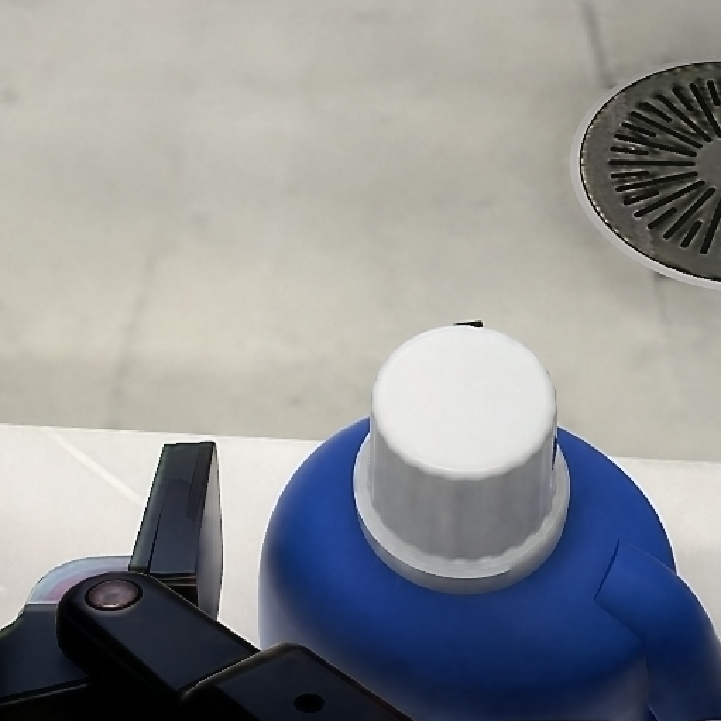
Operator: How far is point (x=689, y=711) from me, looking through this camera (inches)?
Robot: 5.7 inches
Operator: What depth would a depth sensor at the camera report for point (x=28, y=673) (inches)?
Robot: 4.4 inches
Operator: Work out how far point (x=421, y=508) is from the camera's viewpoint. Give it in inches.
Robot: 4.8 inches
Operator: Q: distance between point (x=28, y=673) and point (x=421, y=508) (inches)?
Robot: 1.7 inches
